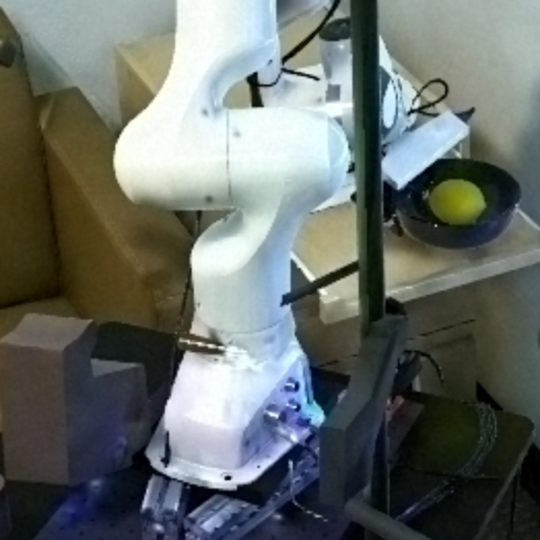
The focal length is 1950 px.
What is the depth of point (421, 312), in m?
3.083
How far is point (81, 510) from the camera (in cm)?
222.3
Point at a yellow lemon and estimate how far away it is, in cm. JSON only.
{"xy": [460, 198], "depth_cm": 276.1}
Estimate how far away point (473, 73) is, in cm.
318.7
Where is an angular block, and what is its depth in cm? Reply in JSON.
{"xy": [48, 405], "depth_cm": 211.3}
